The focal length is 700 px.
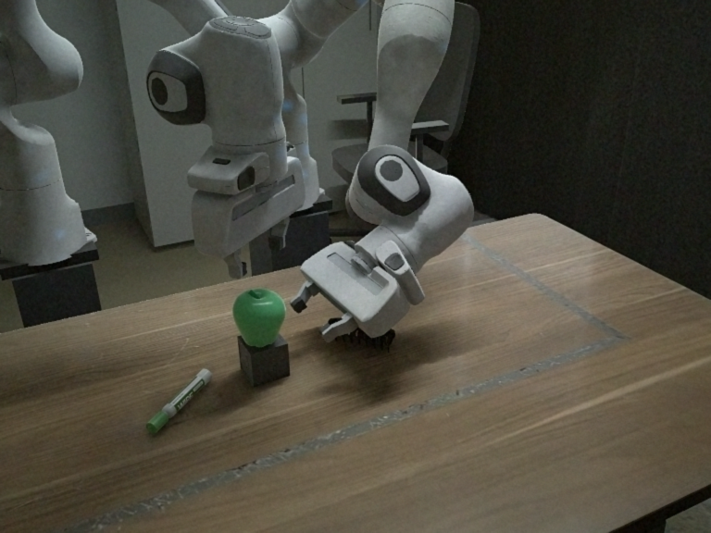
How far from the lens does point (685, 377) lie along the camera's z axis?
37.90 inches

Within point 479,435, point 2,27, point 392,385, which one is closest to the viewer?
point 479,435

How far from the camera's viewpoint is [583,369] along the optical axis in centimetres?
98.2

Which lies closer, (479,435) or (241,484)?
(241,484)

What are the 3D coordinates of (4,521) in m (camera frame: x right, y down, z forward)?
(-0.377, 0.274, 0.747)

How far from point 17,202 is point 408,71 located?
2.378ft

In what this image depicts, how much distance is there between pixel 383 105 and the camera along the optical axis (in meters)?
1.106

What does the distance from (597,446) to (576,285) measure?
1.376 feet

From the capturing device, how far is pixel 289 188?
2.978 feet

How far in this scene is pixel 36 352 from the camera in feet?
3.417

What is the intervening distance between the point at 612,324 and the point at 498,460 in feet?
1.253

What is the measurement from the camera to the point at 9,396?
944 millimetres

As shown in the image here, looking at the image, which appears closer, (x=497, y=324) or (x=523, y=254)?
(x=497, y=324)

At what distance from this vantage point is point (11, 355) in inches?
40.69

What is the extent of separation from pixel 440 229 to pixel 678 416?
39.0 centimetres

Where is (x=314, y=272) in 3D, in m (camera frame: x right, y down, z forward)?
(-0.060, 0.009, 1.020)

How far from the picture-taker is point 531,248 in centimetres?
134.2
